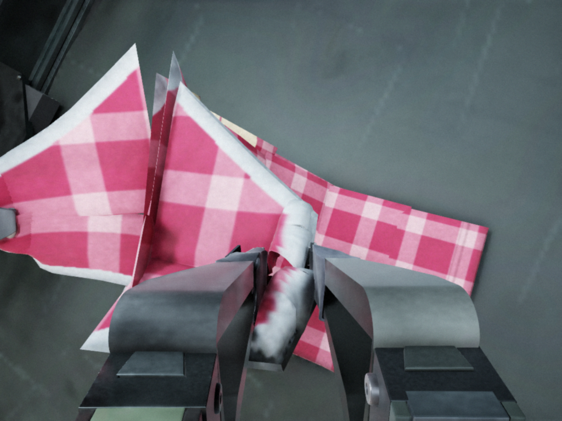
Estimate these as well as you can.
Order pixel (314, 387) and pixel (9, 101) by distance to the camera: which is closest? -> pixel (314, 387)
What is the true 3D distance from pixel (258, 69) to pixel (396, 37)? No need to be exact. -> roughly 0.14 meters
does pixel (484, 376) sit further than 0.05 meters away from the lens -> yes
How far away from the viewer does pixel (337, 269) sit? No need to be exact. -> roughly 0.10 meters
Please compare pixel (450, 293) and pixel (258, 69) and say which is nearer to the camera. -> pixel (450, 293)
